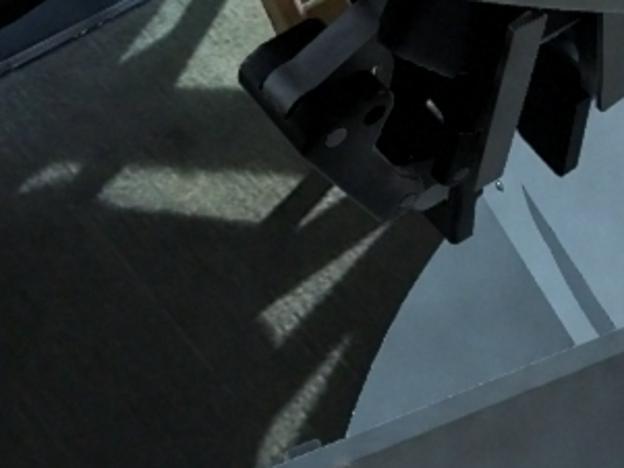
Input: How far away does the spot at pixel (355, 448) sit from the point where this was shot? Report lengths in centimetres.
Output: Looks like 42.7 centimeters.
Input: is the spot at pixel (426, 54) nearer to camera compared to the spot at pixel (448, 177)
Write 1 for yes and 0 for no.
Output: 1
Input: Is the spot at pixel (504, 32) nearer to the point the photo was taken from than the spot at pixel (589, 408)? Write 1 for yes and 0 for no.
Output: 1
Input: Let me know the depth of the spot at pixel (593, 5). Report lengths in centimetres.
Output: Its depth is about 18.5 centimeters.
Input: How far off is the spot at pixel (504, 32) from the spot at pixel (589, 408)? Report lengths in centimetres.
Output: My estimate is 20.4 centimeters.
